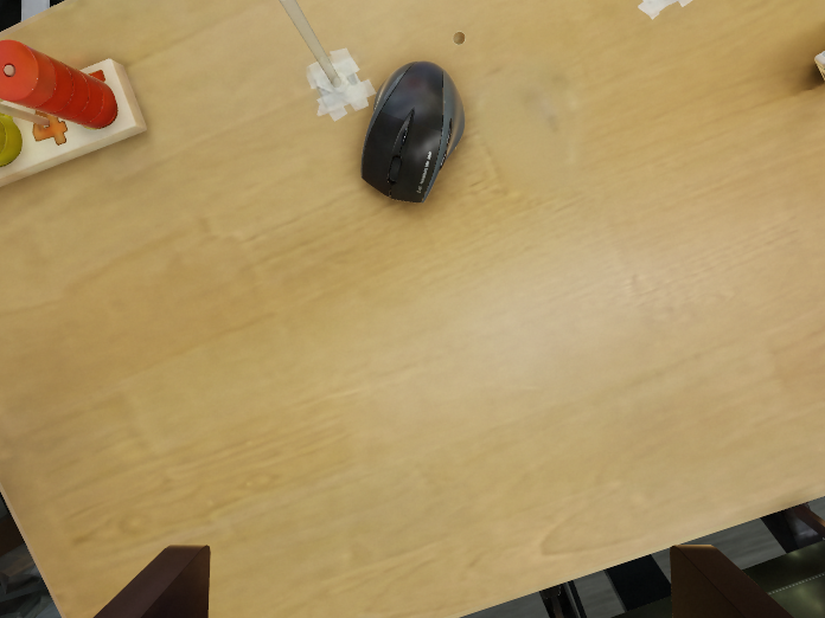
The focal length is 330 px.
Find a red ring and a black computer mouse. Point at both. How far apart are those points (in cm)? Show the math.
Red ring: at (64, 96), depth: about 22.5 cm
Black computer mouse: at (400, 148), depth: about 23.2 cm
Difference across the image: about 22.7 cm
Depth difference = 23.2 - 22.5 = 0.7 cm
Total distance = sqrt(difference across the image^2 + depth difference^2) = sqrt(22.7^2 + 0.7^2) = 22.7 cm
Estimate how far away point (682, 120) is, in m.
0.255
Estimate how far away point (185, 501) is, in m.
0.291
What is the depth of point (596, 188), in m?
0.261
